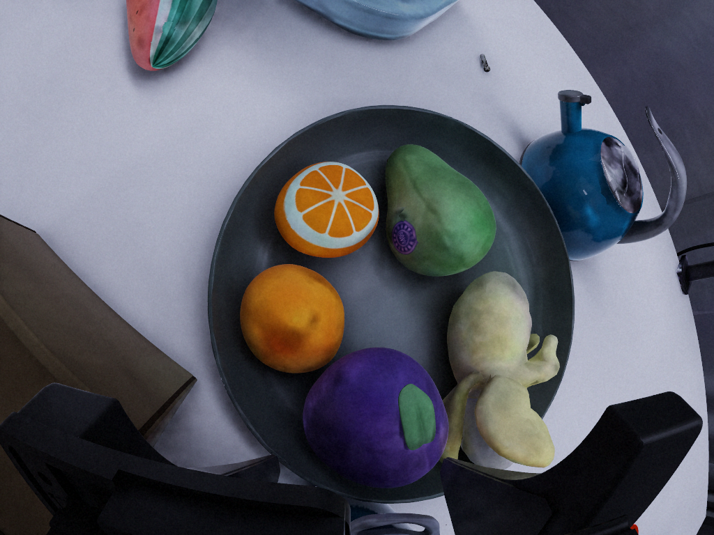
the green toy food located at 429,191 axial distance ahead of gripper: 3.4in
the orange toy food located at 287,304 relative offset (hand frame): left 1.3in, up 2.5in, forward 1.6in
end effector to the purple toy food located at 395,442 axial: 0.3in
left/right shift for the blue kettle located at 570,151: right 6.5in
in-plane offset from the gripper axis to the green toy food located at 429,191: right 1.4in, up 4.3in
alignment offset from the tool axis to the purple toy food located at 395,442: right 0.6in, up 0.3in
gripper lateral delta to the spot at 440,150: right 2.2in
